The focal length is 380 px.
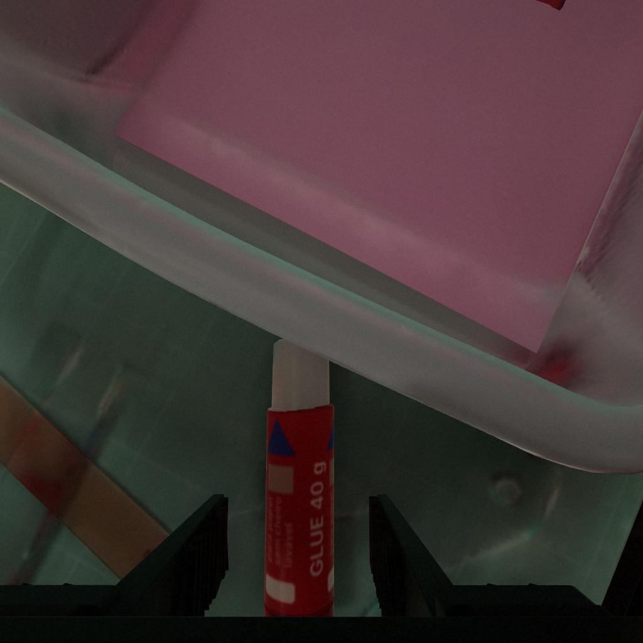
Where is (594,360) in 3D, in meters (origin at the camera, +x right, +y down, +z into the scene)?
(0.100, 0.014, 0.138)

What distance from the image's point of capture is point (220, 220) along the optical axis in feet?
0.595

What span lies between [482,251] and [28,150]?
168mm

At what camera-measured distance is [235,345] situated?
0.178m

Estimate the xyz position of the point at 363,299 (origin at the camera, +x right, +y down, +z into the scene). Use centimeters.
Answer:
(1.1, -0.6, 10.3)

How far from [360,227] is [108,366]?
134 mm

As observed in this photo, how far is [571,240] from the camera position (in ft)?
0.559

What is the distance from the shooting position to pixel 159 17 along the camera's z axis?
0.569 feet

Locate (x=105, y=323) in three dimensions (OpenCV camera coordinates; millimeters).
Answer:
(-102, 1, 180)

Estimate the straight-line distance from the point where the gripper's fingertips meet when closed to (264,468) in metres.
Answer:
0.036

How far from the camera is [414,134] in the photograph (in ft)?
0.582

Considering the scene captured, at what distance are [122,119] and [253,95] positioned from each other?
2.48 inches

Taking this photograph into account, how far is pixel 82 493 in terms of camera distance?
0.551ft

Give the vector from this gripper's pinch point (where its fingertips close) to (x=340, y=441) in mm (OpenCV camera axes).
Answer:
(17, -23, 30)

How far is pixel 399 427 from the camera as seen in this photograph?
17.3 centimetres

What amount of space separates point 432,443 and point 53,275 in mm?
196

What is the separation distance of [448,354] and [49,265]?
18.9 centimetres

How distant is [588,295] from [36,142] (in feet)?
0.672

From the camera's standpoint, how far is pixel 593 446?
0.099 meters

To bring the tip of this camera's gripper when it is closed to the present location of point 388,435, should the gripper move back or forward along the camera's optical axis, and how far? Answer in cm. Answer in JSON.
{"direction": "forward", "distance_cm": 3.1}

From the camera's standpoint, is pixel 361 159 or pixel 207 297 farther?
pixel 361 159

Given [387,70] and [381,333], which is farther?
[387,70]

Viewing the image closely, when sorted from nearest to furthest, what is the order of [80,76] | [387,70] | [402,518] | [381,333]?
1. [381,333]
2. [402,518]
3. [80,76]
4. [387,70]

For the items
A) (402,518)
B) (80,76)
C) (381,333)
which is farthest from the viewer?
(80,76)

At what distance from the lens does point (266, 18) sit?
0.186 m

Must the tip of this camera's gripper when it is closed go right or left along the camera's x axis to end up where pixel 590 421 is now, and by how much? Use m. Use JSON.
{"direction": "right", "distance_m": 0.079}

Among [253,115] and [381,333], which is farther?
[253,115]
